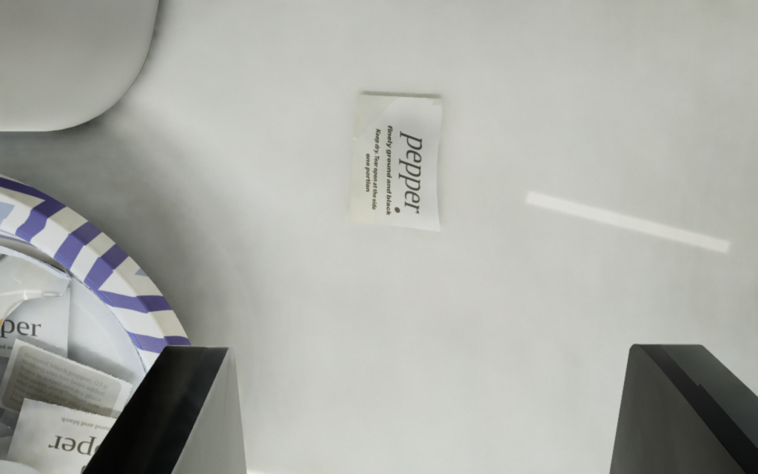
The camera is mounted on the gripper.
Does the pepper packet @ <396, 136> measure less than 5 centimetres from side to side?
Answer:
Yes
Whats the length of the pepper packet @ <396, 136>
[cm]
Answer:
The object referred to as the pepper packet @ <396, 136> is roughly 3.8 centimetres long.
